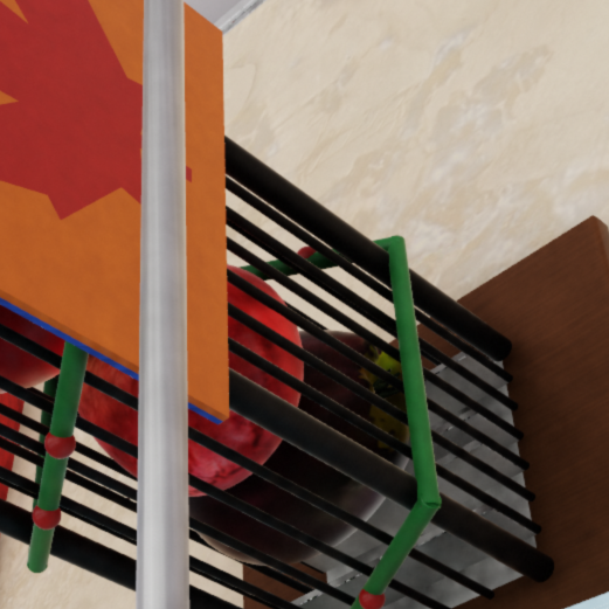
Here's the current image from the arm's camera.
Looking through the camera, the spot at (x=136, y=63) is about 33 cm away.
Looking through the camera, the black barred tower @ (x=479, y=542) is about 37 cm away.
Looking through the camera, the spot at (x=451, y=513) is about 36 cm away.
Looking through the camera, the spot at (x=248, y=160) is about 38 cm away.
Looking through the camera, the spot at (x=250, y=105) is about 69 cm away.
